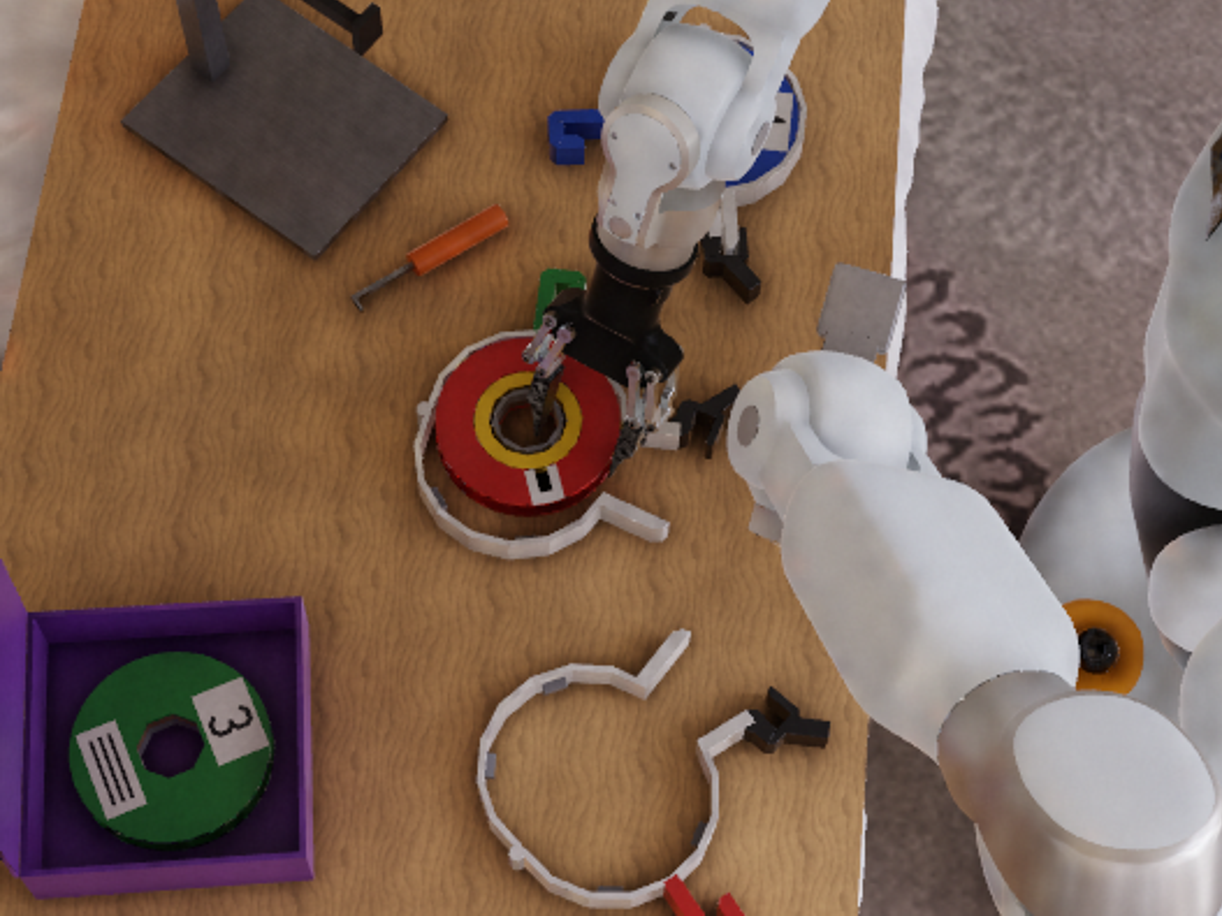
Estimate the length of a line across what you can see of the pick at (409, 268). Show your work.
Real span ~ 12.4 cm
Edge pixels: (352, 302), (502, 213)
Span in pixels = sqrt((502 - 352)**2 + (302 - 213)**2) = 174 px
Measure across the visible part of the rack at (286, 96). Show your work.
Real span ~ 18.5 cm
Edge pixels: (181, 18), (400, 171)
Span in pixels = sqrt((400 - 181)**2 + (171 - 18)**2) = 267 px
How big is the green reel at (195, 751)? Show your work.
Real span ~ 12.7 cm
Edge pixels: (69, 751), (273, 751)
Span in pixels = 273 - 69 = 204 px
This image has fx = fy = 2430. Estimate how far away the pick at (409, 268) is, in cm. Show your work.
Depth = focal length * real span / span in pixels = 2430 * 12.4 / 174 = 173.2 cm
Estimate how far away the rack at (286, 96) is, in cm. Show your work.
Depth = focal length * real span / span in pixels = 2430 * 18.5 / 267 = 168.4 cm
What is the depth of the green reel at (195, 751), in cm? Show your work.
Depth = focal length * real span / span in pixels = 2430 * 12.7 / 204 = 151.3 cm
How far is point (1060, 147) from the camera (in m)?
2.607
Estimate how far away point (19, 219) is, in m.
1.796
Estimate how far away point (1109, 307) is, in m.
2.530
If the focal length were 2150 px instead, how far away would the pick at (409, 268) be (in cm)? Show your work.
Depth = focal length * real span / span in pixels = 2150 * 12.4 / 174 = 153.2 cm
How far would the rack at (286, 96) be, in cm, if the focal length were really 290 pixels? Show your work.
Depth = focal length * real span / span in pixels = 290 * 18.5 / 267 = 20.1 cm
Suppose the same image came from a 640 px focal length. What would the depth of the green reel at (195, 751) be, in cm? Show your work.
Depth = focal length * real span / span in pixels = 640 * 12.7 / 204 = 39.8 cm
